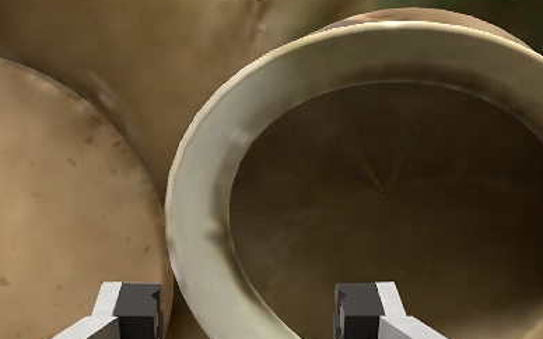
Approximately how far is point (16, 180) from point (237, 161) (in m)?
0.196

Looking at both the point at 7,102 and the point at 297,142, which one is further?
the point at 7,102

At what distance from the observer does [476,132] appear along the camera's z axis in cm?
25.7

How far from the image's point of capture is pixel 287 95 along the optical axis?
209mm

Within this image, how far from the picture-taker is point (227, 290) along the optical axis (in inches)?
8.62

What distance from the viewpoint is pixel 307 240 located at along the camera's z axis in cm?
27.3

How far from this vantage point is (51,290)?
375 millimetres

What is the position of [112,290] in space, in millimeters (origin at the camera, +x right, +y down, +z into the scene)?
(-39, 30, 176)

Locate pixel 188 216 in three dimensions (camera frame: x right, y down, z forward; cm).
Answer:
(-2.4, 1.4, 21.2)

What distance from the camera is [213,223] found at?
0.215 meters

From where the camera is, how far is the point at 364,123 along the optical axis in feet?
0.862

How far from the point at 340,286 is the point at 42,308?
0.243 metres

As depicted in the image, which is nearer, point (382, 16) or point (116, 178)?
point (382, 16)

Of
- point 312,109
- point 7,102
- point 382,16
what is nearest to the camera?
point 382,16

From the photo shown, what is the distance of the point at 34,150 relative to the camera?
1.212 feet

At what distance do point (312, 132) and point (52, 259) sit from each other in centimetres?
18.1

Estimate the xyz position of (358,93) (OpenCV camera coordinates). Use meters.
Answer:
(0.030, -0.027, 0.255)

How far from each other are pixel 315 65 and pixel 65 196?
0.688 ft

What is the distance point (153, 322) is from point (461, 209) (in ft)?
0.466

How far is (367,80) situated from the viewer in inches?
8.26

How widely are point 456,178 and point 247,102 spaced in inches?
3.86

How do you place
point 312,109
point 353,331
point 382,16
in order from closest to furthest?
1. point 353,331
2. point 382,16
3. point 312,109
